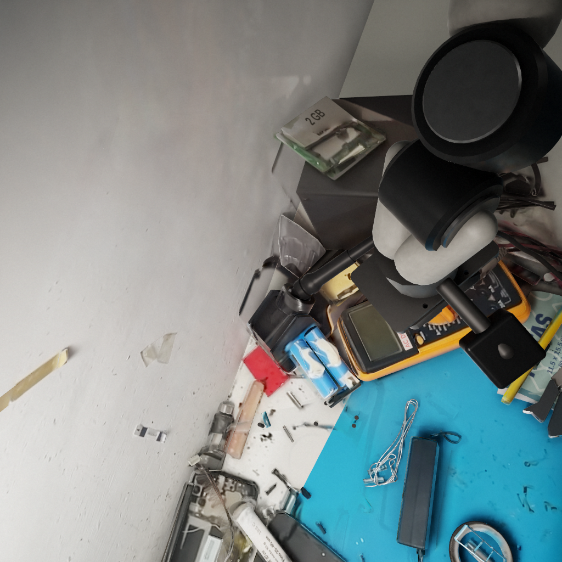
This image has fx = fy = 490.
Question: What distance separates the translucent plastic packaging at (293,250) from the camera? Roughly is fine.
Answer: 59 centimeters.

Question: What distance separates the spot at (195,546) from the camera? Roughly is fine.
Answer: 50 centimeters.

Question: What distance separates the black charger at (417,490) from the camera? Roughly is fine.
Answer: 44 centimeters.

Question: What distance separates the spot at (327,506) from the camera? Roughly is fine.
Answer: 49 centimeters.

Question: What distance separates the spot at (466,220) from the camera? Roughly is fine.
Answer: 28 centimeters.

